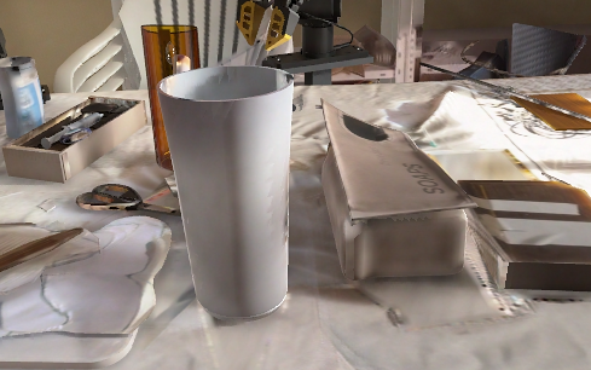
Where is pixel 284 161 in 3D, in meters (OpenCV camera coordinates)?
(-0.009, -0.018, 0.515)

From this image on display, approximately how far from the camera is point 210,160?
48.4cm

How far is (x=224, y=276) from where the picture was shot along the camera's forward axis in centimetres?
53.3

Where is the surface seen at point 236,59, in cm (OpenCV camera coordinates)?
(-15.7, -33.2, 173.7)

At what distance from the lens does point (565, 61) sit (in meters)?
1.415

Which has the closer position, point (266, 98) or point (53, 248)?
point (266, 98)

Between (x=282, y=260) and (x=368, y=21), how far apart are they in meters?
2.070

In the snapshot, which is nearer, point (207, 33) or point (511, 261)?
point (511, 261)

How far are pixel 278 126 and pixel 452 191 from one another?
0.659 feet

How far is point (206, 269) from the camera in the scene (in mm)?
537

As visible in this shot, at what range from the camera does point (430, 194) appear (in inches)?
23.65

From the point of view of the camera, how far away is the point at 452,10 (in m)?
2.490

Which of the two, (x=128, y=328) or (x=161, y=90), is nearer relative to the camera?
(x=161, y=90)

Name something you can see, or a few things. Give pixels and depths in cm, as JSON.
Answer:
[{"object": "wooden tray", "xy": [74, 156], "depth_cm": 83.2}, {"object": "tall tapered container", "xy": [226, 206], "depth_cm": 50.2}, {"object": "white paper", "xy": [11, 318], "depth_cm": 54.6}, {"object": "brown rectangular block", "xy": [557, 232], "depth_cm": 63.1}]

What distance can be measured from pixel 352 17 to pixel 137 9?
98.7 centimetres

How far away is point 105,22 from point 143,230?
194.3 cm

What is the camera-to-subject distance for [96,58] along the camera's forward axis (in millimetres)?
1669

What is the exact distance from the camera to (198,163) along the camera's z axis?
19.24 inches
